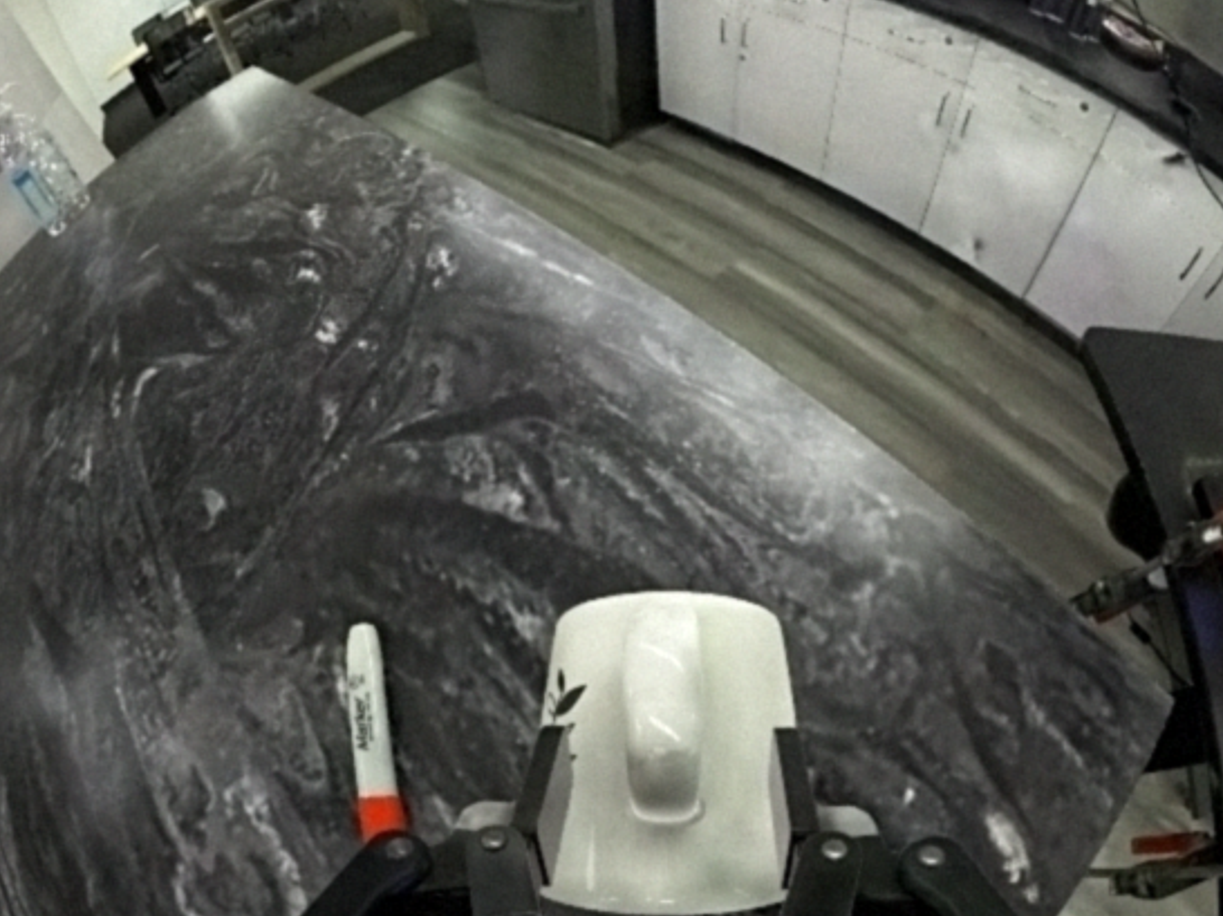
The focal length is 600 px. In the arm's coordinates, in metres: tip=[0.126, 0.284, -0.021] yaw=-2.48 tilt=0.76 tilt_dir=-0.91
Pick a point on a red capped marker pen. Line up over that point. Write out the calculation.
Red capped marker pen: at (370, 778)
Spot straight below the gripper: (671, 752)
Error right in the picture ≈ -0.141 m
Error up in the picture ≈ -0.020 m
Picture right, in the arm's axes = (cos(yaw), sin(yaw)) = (cos(-2.48), sin(-2.48)) = (-0.789, -0.614)
Picture up, in the arm's axes = (-sin(yaw), cos(yaw)) = (0.614, -0.789)
Move = error right * picture right + error up * picture up = -0.141 * (-0.789, -0.614) + (-0.020) * (0.614, -0.789) = (0.099, 0.102) m
New position = tip + move = (0.126, 0.284) + (0.099, 0.102) = (0.225, 0.386) m
Length of the move = sqrt(0.099^2 + 0.102^2) = 0.142 m
Already lined up (within 0.02 m)? 0.142 >= 0.02, so no
